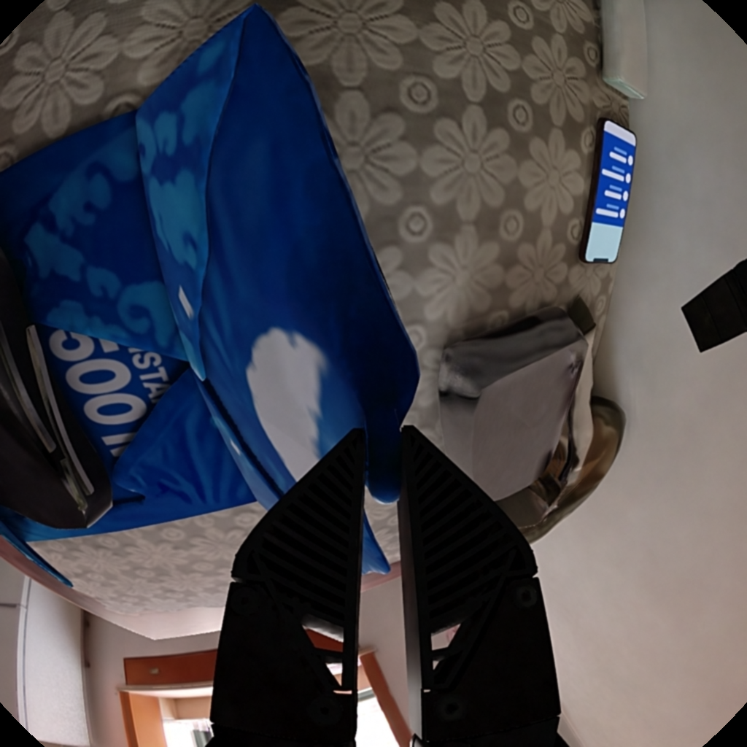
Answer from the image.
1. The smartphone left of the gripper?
no
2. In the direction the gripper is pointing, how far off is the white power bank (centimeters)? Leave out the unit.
25.7
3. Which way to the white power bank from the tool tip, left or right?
right
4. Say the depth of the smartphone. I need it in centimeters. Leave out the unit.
26.5
